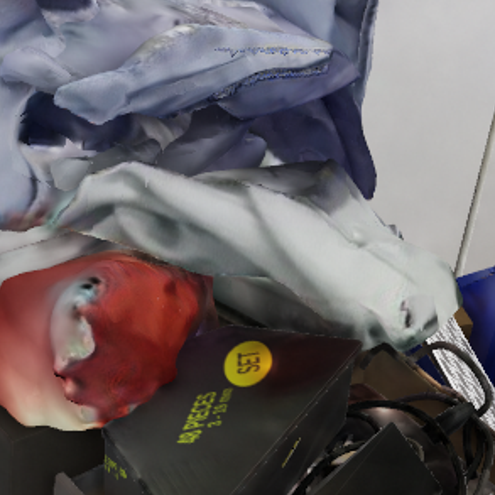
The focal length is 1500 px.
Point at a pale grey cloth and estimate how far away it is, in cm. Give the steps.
Position in the image: (335, 276)
Edges: (128, 161), (452, 314)
Apparent size = sqrt((452 - 128)**2 + (314 - 161)**2) = 358 px
Actual size ~ 27.5 cm
Distance from the camera = focal length * actual size / apparent size = 1500 * 27.5 / 358 = 115.2 cm
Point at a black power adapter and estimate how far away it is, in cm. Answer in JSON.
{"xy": [374, 494], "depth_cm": 104.9}
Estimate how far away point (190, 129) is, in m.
1.196
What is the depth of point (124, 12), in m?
1.135
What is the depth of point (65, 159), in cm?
109.3
